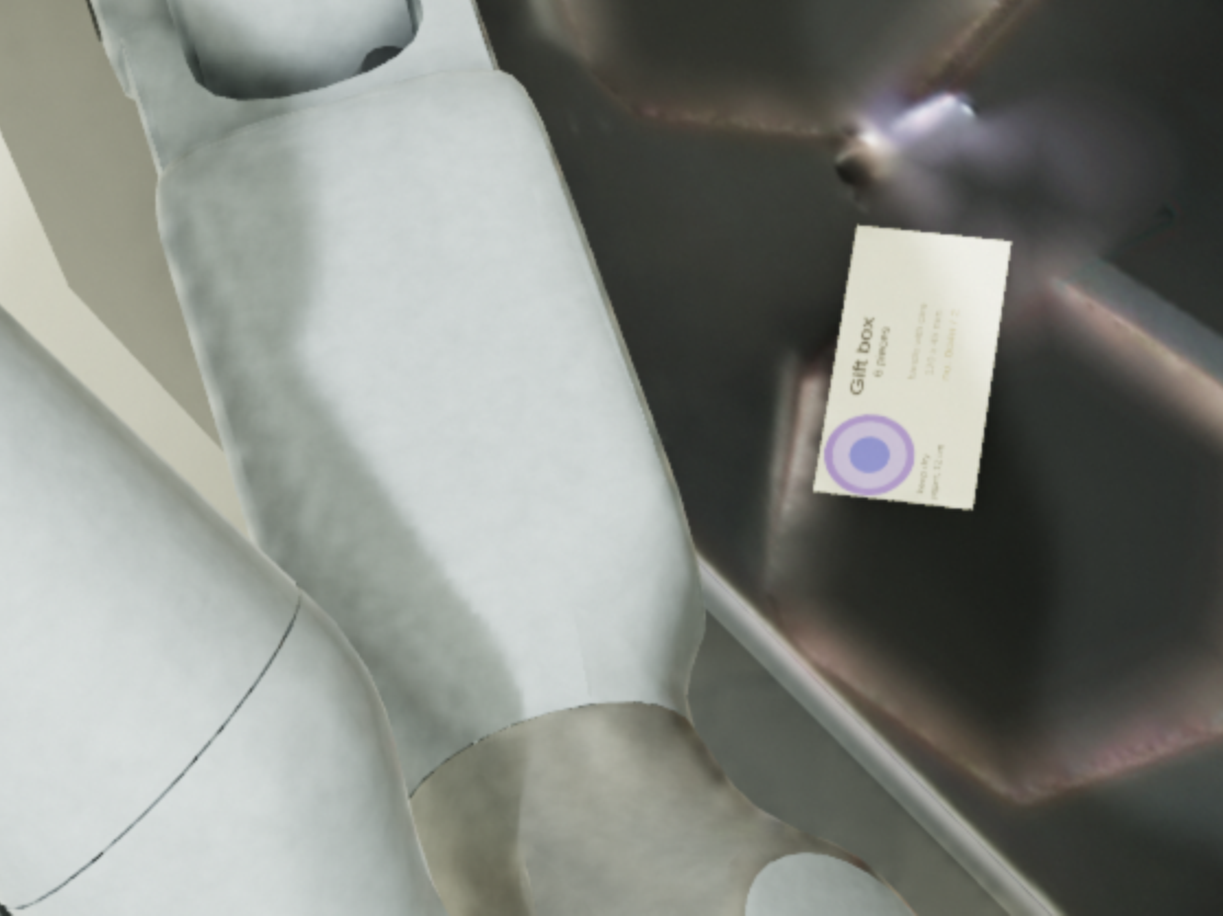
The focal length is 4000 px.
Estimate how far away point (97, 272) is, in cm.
200.1
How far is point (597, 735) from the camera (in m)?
0.88
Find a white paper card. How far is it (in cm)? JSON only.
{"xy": [943, 349], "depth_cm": 121.9}
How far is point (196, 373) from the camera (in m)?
1.96
